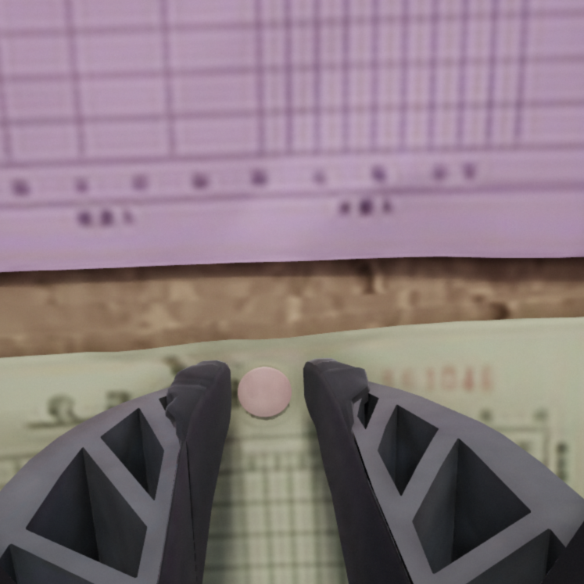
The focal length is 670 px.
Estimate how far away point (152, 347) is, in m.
0.132
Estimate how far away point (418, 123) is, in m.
0.118
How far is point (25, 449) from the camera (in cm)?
13.4
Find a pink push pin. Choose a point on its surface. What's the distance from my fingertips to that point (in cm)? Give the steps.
Where the fingertips would meet: at (256, 405), depth ≈ 12.3 cm
Pink push pin: at (255, 396), depth ≈ 13.1 cm
Ahead = object depth − fingertip depth = 13.1 − 12.3 = 0.8 cm
Right of the fingertips ≈ 0.0 cm
Down from the fingertips ≈ 0.0 cm
Distance = √(ahead² + right² + down²) = √(0.8² + 0.0² + 0.0²) = 0.8 cm
